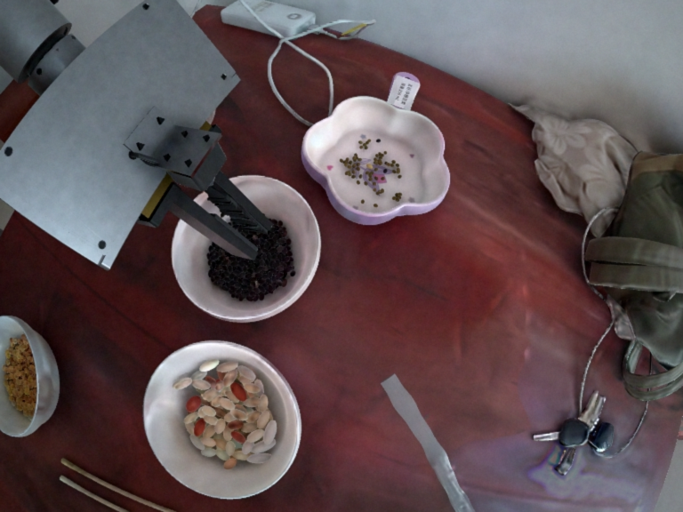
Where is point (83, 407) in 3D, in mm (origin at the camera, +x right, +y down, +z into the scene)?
(-263, 155, 224)

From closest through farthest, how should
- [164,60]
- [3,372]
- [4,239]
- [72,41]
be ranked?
[72,41], [164,60], [3,372], [4,239]

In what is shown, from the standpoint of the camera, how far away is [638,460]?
247 millimetres

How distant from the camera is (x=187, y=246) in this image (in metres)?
0.251

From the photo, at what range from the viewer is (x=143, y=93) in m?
0.130

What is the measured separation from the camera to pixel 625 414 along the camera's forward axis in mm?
269

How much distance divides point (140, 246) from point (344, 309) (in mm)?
217

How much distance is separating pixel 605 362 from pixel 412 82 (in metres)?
0.424

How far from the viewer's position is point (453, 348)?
0.283 metres

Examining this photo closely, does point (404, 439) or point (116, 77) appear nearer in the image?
point (116, 77)

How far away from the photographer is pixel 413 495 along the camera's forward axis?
9.23 inches

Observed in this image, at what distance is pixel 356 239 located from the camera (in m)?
0.308

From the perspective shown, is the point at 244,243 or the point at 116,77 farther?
the point at 244,243

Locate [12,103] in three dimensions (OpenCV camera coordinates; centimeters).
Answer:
(-131.5, -61.1, 67.8)

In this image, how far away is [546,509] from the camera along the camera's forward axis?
22.9 centimetres

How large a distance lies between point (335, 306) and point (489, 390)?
0.175 meters

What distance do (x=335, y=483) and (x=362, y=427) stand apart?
0.195 feet
